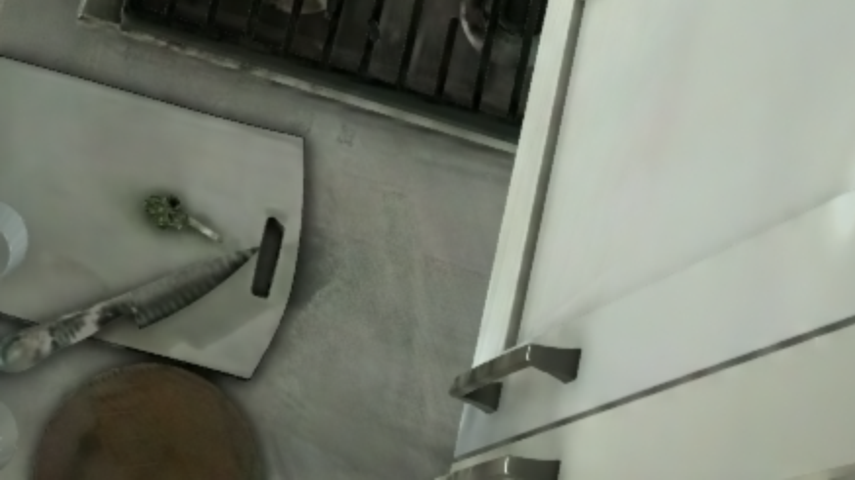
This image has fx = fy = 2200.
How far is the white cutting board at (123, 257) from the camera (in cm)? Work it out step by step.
Actual size ≈ 21.4 cm
Opposite edges: (101, 342), (165, 102)
Size in pixels = sqrt((165 - 101)^2 + (342 - 102)^2) = 248 px
Depth = focal length * actual size / size in pixels = 2200 * 21.4 / 248 = 189.8 cm
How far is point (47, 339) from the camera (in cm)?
179.3
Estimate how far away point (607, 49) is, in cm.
133.8
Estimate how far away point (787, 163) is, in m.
1.015
